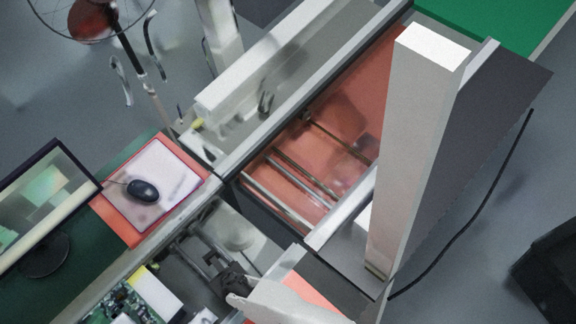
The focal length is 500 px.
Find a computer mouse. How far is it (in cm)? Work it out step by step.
Location: (141, 189)
Endpoints: (129, 183), (158, 198)
Size in pixels = √((158 − 129)² + (198 − 183)²) = 33 px
Real size ≈ 10.7 cm
Depth = focal length × real size / size in pixels = 500 × 10.7 / 33 = 162.1 cm
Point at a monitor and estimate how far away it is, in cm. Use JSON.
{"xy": [42, 247], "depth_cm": 152.5}
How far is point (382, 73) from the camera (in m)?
1.993
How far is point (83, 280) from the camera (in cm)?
148.2
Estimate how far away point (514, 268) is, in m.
2.246
